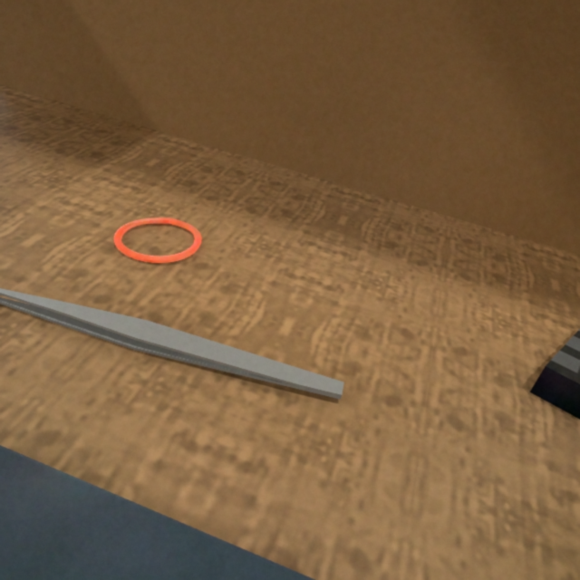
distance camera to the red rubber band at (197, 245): 21.6 centimeters
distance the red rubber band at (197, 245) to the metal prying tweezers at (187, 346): 6.2 centimeters
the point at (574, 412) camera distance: 17.6 centimeters
